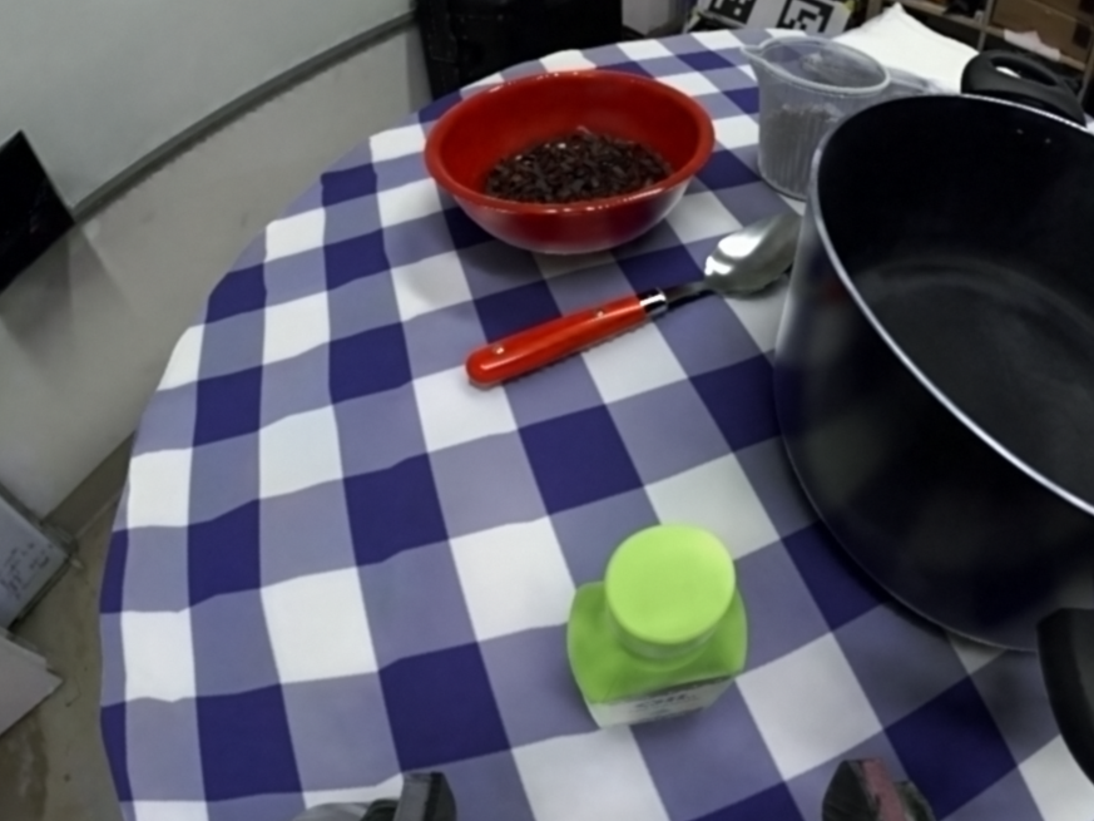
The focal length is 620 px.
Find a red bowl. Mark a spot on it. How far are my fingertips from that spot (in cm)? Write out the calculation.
Where the fingertips would meet: pixel (643, 769), depth ≈ 9.6 cm
Red bowl: pixel (668, 125), depth ≈ 37.2 cm
Forward = object depth − fingertip depth = 37.2 − 9.6 = 27.6 cm
Right of the fingertips ≈ 3.7 cm
Down from the fingertips ≈ -21.3 cm
Distance = √(forward² + right² + down²) = √(27.6² + 3.7² + (-21.3)²) = 35.1 cm
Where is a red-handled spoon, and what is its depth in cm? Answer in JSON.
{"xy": [743, 271], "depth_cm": 32.6}
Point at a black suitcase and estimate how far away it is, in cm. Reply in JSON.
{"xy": [493, 15], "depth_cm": 107.6}
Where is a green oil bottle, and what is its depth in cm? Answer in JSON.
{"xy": [666, 634], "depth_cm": 9.6}
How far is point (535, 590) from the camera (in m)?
0.22
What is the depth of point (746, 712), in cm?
18.3
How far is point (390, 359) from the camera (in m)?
0.30
